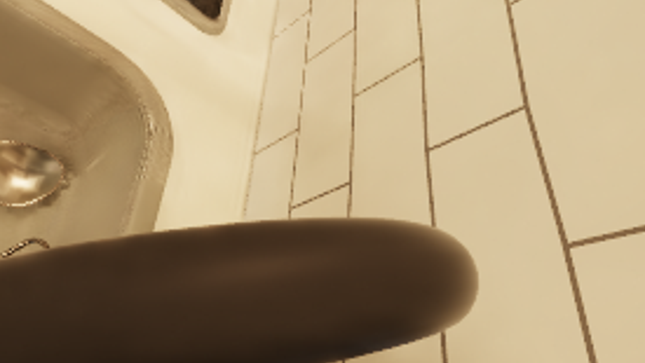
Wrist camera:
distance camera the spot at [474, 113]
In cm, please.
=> Approx. 15.7 cm.
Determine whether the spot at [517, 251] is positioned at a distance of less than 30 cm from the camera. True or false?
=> True.
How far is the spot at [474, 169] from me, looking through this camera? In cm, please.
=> Approx. 14.6 cm.
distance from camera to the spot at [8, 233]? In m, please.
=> Approx. 0.207 m.
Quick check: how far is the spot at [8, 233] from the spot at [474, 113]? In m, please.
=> Approx. 0.216 m.
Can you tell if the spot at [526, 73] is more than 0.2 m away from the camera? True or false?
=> False.
